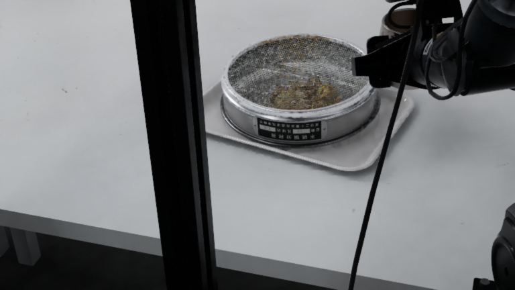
**How wide is the silver sieve from the gripper's point of view? Reply in plain English.**
The estimated width of the silver sieve is 19.3 centimeters.

**Depth estimate for the silver sieve, please. Reply in plain English.**
From the lens, the silver sieve is about 98.9 centimeters away.

